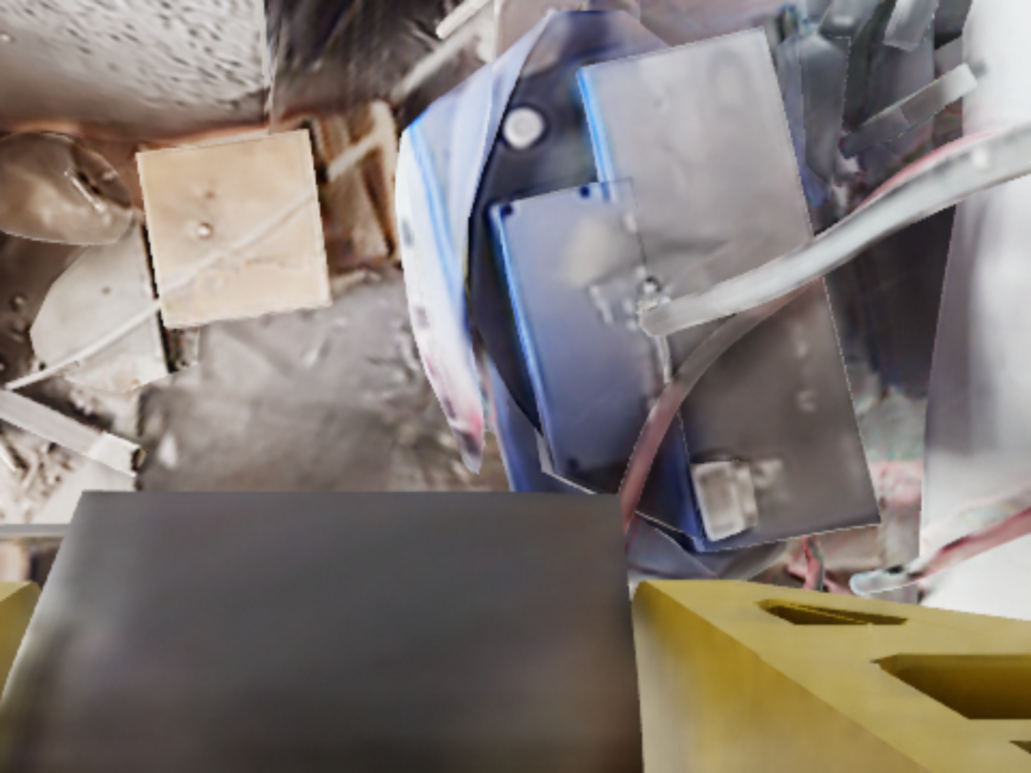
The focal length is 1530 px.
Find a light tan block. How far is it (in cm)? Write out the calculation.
Pixel: (213, 230)
Opposite edges: (222, 141), (247, 317)
Span in pixels = √((247 − 222)² + (317 − 141)²) = 178 px
True span ≈ 11.7 cm
Depth = focal length × true span ÷ span in pixels = 1530 × 11.7 ÷ 178 = 100.6 cm
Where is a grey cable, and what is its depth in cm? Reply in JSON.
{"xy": [948, 187], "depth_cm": 20.7}
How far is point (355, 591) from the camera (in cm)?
8.1
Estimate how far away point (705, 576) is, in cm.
68.0
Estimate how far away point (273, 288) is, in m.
1.017
